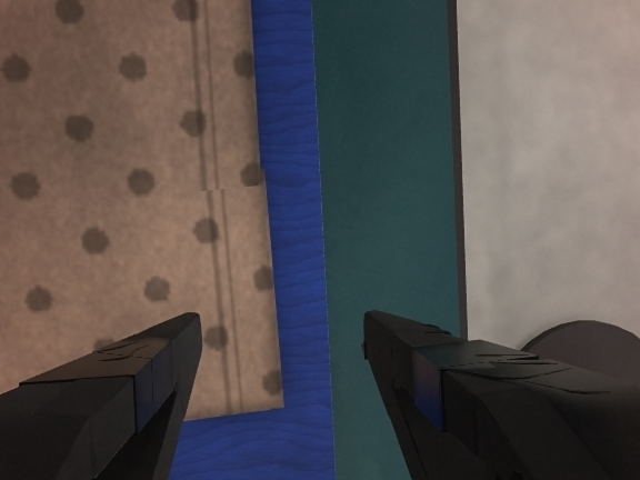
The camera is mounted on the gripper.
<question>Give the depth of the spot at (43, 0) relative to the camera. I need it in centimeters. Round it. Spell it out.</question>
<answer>nineteen centimetres</answer>
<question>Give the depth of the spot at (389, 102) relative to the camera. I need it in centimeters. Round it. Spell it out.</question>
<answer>thirty-two centimetres</answer>
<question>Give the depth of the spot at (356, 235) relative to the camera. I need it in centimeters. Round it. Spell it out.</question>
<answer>thirty-two centimetres</answer>
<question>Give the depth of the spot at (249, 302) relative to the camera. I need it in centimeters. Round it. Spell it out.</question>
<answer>twenty-two centimetres</answer>
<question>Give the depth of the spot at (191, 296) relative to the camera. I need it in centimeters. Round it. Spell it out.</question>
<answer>twenty-one centimetres</answer>
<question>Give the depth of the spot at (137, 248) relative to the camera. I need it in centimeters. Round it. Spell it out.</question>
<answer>twenty-one centimetres</answer>
